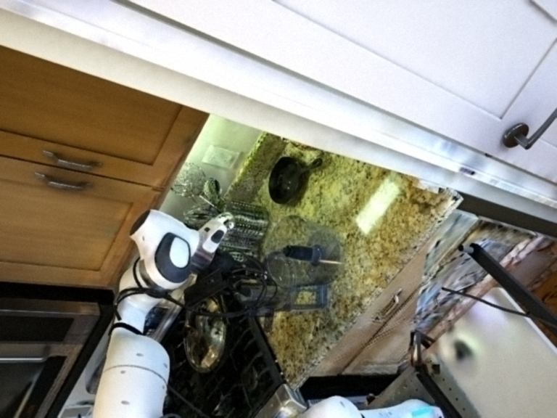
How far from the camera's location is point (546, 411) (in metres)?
1.038

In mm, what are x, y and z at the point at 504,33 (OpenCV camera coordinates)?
(426, -330, 989)

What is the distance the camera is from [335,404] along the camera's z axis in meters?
0.974

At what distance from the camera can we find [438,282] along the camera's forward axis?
1536 millimetres

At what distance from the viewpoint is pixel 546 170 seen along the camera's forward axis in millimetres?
1313

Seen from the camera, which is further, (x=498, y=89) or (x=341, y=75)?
(x=498, y=89)

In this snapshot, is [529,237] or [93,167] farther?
[529,237]

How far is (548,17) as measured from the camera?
1.014 m

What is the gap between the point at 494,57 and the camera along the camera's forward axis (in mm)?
1015

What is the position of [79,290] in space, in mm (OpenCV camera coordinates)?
(-552, 226, 1454)

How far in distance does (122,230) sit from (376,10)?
0.850 m

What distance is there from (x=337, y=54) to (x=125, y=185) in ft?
2.164

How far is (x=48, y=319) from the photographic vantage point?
1.360 m

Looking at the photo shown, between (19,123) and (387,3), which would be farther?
(19,123)

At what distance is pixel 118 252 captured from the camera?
140.2cm

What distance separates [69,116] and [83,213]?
275 millimetres

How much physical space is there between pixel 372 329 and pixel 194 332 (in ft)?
2.002

